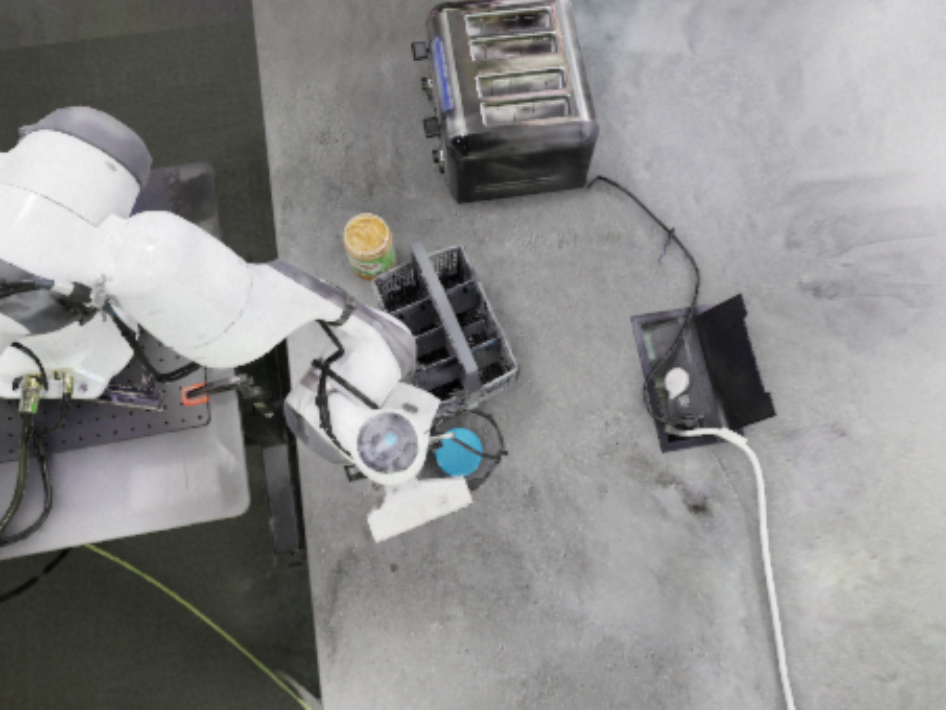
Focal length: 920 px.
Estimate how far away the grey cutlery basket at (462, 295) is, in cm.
138.6
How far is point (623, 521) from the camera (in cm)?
140.2
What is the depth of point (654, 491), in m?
1.418
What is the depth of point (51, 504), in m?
1.354
